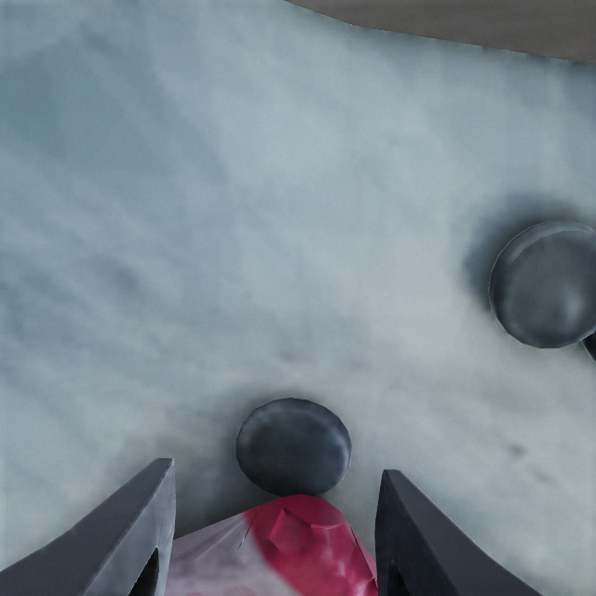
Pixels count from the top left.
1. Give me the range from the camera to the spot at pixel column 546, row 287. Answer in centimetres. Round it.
11 centimeters
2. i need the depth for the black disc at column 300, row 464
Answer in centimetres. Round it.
13 centimeters
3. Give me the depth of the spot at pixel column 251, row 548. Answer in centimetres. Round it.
12 centimeters
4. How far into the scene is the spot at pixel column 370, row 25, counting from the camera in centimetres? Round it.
9 centimeters
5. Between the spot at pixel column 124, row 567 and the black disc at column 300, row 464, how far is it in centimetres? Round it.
5 centimeters
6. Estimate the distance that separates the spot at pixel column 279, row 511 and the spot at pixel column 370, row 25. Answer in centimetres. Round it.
9 centimeters
